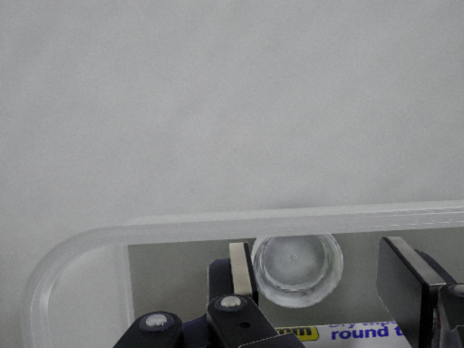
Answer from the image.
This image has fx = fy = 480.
Query: Compute the x-y correction (tool frame, no approach) needed to point the gripper at point column 9, row 129.
a) 10.4 cm left; 4.5 cm down
b) 10.4 cm right; 4.5 cm up
c) 10.4 cm right; 4.5 cm down
d) 10.4 cm left; 4.5 cm up
Result: d
Query: Compute the x-y correction (tool frame, no approach) needed to point the gripper at point column 256, row 117.
a) 1.9 cm left; 4.9 cm down
b) 1.9 cm left; 4.9 cm up
Result: b
Query: Compute the x-y correction (tool frame, no approach) needed to point the gripper at point column 9, row 30.
a) 10.0 cm right; 7.8 cm down
b) 10.0 cm left; 7.8 cm down
c) 10.0 cm right; 7.8 cm up
d) 10.0 cm left; 7.8 cm up
Result: d
Query: How far ahead along the tool axis is point column 9, row 129 from the TCP in cm?
Result: 1.4 cm
Query: Forward distance along the tool axis, fingertips to point column 256, row 117 in cm?
Result: 1.5 cm
